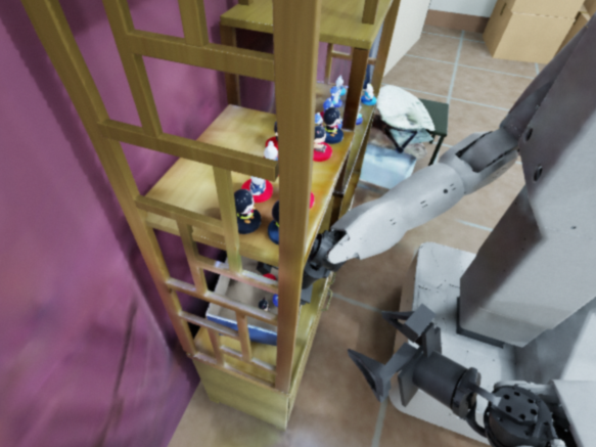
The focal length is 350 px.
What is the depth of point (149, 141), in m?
0.345
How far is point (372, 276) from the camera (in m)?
1.368
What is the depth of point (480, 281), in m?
0.852
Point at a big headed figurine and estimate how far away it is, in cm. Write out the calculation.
Pixel: (331, 112)
Edges: (333, 106), (333, 143)
Apparent span = 143 - 106 = 37 px
Real span ~ 6.2 cm
Depth = focal length * real span / apparent span = 350 * 6.2 / 37 = 58.6 cm
